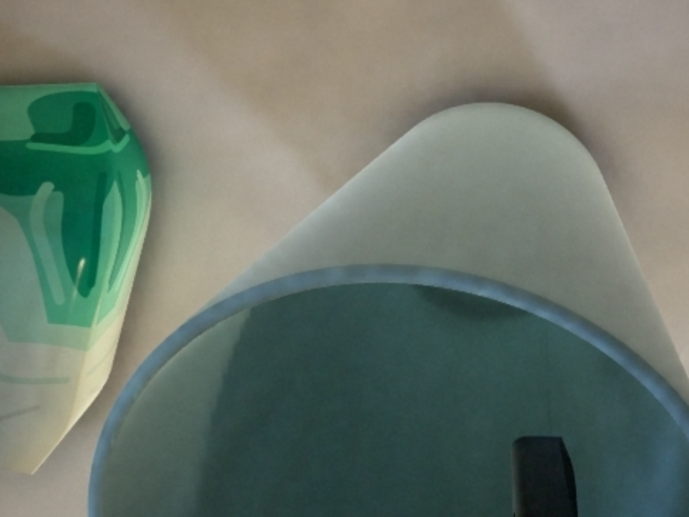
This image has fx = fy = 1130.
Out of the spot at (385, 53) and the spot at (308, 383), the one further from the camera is the spot at (385, 53).
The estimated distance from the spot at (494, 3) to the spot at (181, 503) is 5.1in.
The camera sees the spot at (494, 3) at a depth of 9.6in.
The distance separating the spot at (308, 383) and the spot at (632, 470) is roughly 2.5in.
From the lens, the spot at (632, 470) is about 7.6in away.
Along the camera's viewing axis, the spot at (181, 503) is 7.0in out.
